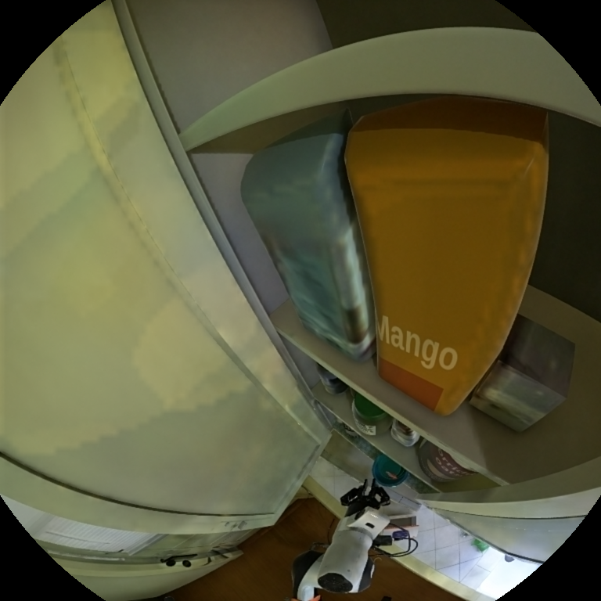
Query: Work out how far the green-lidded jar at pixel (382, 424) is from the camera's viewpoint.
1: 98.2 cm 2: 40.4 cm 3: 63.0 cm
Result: 2
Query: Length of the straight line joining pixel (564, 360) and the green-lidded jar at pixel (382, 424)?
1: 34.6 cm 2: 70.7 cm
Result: 1
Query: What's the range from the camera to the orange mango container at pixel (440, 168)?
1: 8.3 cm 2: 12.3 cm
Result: 1
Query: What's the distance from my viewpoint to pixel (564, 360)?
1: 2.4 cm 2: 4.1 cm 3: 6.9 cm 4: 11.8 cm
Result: 4
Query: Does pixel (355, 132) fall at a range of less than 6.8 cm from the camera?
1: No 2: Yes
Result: 1
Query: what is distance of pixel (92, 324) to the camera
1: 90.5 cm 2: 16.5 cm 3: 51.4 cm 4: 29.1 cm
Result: 2
